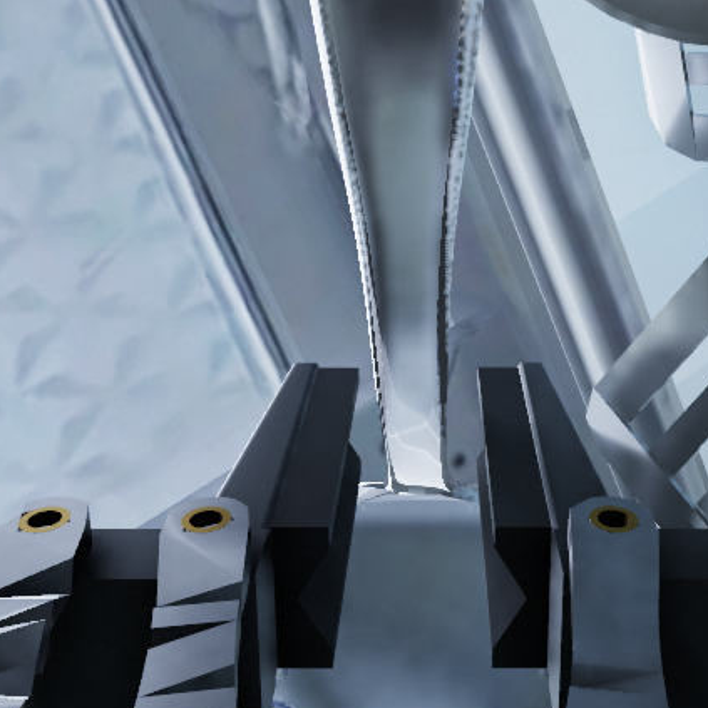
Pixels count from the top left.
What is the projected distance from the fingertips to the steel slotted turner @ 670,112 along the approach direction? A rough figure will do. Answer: Roughly 0.07 m
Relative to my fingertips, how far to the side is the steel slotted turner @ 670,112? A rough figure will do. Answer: 0.06 m to the right
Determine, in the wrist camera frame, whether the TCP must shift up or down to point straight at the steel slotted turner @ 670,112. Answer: Up
